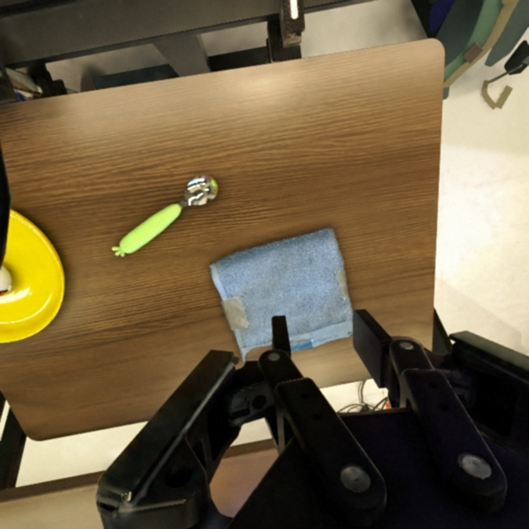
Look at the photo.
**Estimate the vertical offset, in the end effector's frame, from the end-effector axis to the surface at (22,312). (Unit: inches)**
3.6 inches down.

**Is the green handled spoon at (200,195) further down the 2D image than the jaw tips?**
No.

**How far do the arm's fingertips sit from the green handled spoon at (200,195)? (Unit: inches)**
10.3 inches.

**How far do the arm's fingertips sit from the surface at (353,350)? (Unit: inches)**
13.5 inches.

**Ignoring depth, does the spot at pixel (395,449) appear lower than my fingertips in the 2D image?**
Yes.

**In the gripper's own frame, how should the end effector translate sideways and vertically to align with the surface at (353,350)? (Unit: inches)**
4.4 inches right / 6.9 inches down.

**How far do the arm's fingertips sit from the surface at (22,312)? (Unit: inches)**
16.3 inches.

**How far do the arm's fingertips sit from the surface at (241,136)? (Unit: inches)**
10.6 inches.

